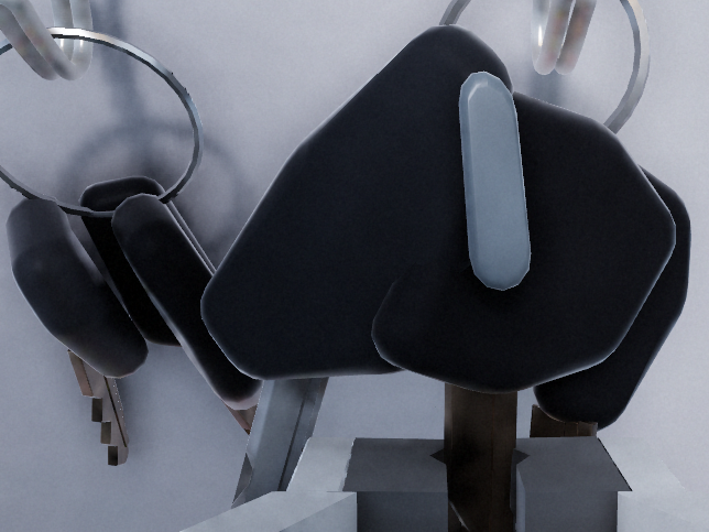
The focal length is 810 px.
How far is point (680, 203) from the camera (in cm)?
9.0
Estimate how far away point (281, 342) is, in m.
0.081
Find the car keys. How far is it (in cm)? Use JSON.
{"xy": [53, 263], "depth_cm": 10.0}
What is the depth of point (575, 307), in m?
0.080
